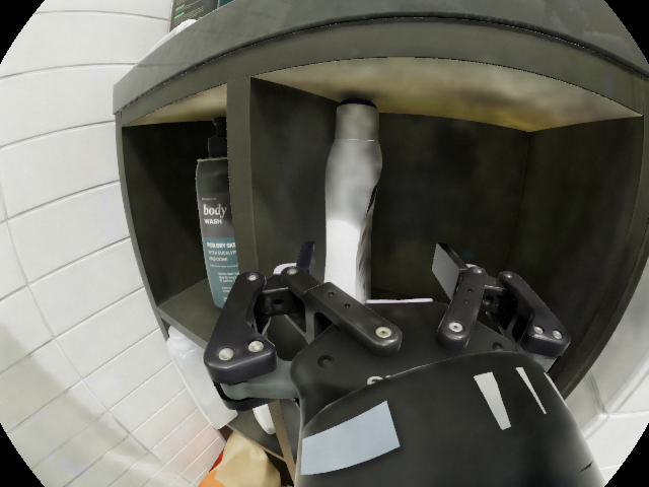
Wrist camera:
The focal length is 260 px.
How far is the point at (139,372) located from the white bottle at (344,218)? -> 0.384 m
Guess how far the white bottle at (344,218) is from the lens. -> 0.167 m
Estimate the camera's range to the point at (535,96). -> 0.082 m
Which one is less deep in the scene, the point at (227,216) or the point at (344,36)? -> the point at (344,36)
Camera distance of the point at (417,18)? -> 0.069 m
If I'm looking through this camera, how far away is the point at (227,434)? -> 0.447 m
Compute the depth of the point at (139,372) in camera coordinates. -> 0.284 m
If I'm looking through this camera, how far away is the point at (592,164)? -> 0.083 m
